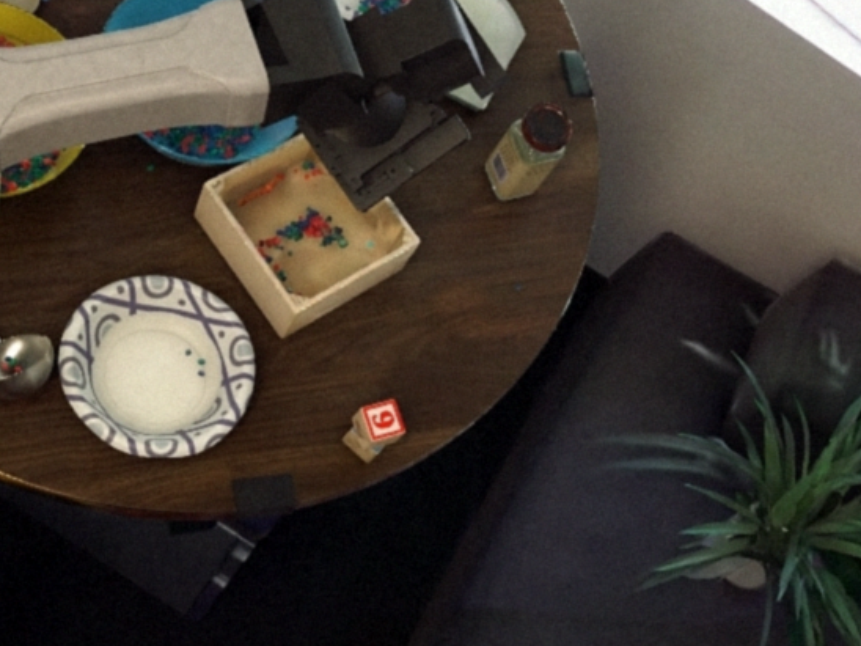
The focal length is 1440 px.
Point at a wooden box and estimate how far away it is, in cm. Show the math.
Pixel: (293, 195)
Endpoints: (256, 157), (355, 296)
Size in the image = √((355 − 256)² + (296 − 157)²) = 171 px
True size ≈ 14.2 cm
Distance from the camera = focal length × true size / size in the image = 1440 × 14.2 / 171 = 119.6 cm
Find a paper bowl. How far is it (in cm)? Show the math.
Pixel: (143, 338)
Endpoints: (59, 366), (254, 366)
Size in the image = 254 − 59 = 195 px
True size ≈ 14.9 cm
Distance from the camera = focal length × true size / size in the image = 1440 × 14.9 / 195 = 110.0 cm
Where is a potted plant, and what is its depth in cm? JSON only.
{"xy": [802, 541], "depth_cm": 185.8}
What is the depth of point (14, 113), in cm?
80.6
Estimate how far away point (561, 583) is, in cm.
195.6
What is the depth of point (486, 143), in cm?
135.2
